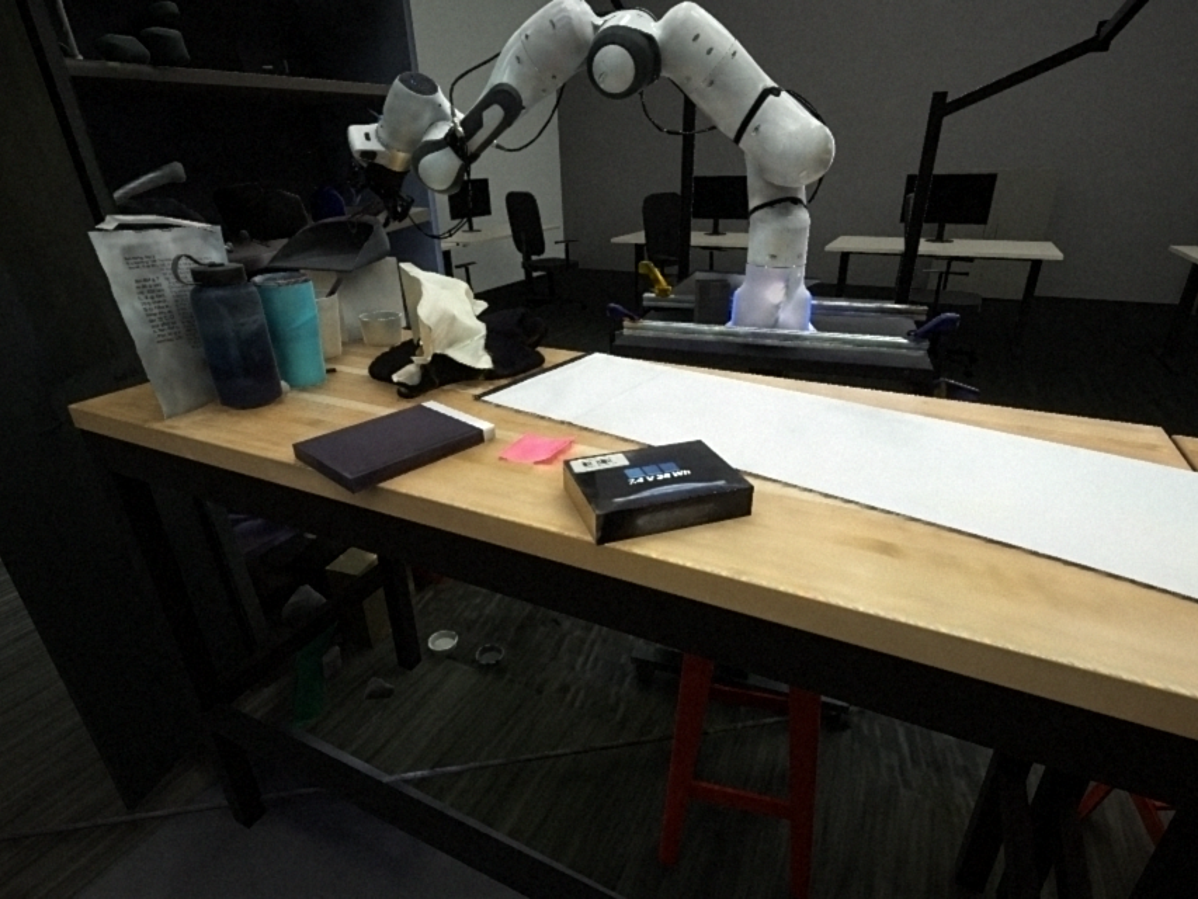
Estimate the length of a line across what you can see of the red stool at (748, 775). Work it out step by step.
Physical span ≈ 27.1 cm
Edge pixels: (669, 766), (815, 784)
Span in pixels = sqrt((815 - 669)^2 + (784 - 766)^2) = 147 px
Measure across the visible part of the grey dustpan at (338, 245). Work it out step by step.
Physical span ≈ 21.6 cm
Edge pixels: (281, 268), (383, 227)
Span in pixels = sqrt((383 - 281)^2 + (268 - 227)^2) = 110 px
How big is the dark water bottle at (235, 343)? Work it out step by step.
Physical span ≈ 18.5 cm
Edge pixels: (221, 285), (252, 408)
Span in pixels = sqrt((252 - 221)^2 + (408 - 285)^2) = 127 px
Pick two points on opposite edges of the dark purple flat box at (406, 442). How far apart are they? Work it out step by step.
Physical span ≈ 21.5 cm
Edge pixels: (316, 471), (478, 420)
Span in pixels = sqrt((478 - 316)^2 + (471 - 420)^2) = 170 px
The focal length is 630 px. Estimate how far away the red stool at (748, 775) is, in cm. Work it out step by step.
Depth = focal length * physical span / span in pixels = 630 * 27.1 / 147 = 116.1 cm
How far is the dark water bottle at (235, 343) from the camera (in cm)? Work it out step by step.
Depth = focal length * physical span / span in pixels = 630 * 18.5 / 127 = 91.8 cm
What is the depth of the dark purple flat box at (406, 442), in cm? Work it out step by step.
Depth = focal length * physical span / span in pixels = 630 * 21.5 / 170 = 79.7 cm
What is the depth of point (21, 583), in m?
1.156
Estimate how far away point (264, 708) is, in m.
1.744
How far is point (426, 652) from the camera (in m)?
1.931
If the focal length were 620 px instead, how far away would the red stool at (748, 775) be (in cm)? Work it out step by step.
Depth = focal length * physical span / span in pixels = 620 * 27.1 / 147 = 114.3 cm
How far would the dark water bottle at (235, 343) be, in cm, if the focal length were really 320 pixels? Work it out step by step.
Depth = focal length * physical span / span in pixels = 320 * 18.5 / 127 = 46.6 cm
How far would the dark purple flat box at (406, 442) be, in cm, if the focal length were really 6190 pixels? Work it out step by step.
Depth = focal length * physical span / span in pixels = 6190 * 21.5 / 170 = 782.9 cm
